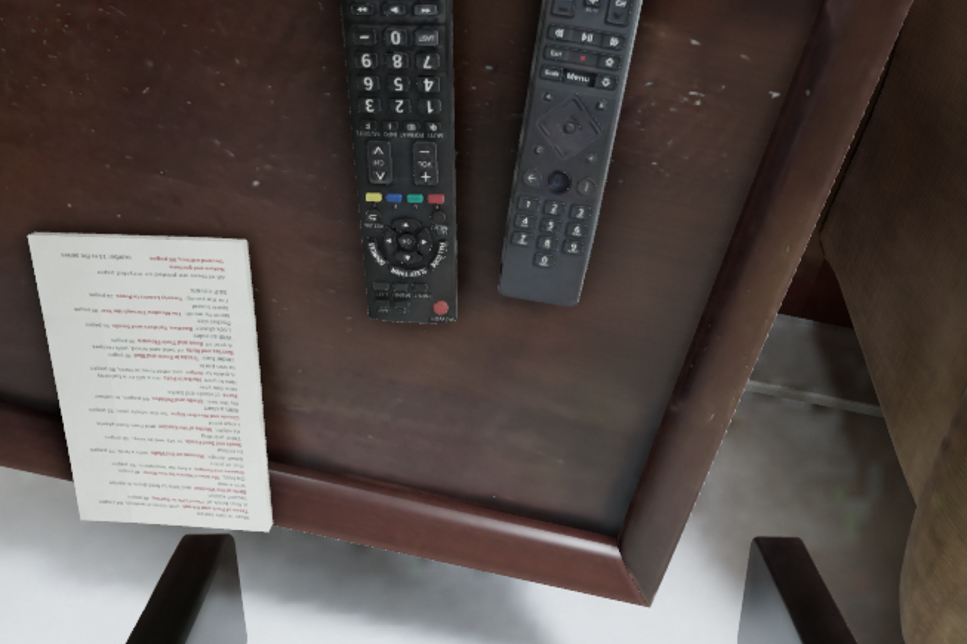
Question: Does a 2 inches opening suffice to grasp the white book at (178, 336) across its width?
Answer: no

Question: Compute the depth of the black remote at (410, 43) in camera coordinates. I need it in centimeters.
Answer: 43.7 centimeters

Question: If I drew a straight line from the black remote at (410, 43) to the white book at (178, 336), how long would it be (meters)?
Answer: 0.223 meters

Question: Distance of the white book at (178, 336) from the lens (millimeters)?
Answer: 547 millimeters

